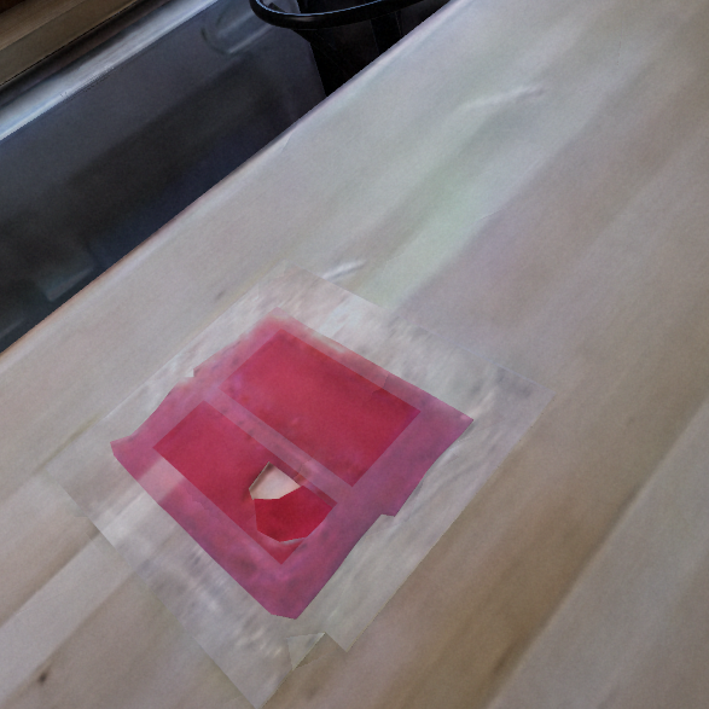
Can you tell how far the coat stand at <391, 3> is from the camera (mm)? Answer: 755
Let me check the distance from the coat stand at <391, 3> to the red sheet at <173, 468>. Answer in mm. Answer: 607
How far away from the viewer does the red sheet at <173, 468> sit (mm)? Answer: 372
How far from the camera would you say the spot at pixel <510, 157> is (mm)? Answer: 474
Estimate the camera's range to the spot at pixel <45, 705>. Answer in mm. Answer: 308
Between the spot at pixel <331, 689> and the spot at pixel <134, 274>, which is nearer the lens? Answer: spot at pixel <331, 689>
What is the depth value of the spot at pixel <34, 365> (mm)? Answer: 461
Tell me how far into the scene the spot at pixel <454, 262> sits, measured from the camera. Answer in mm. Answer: 422
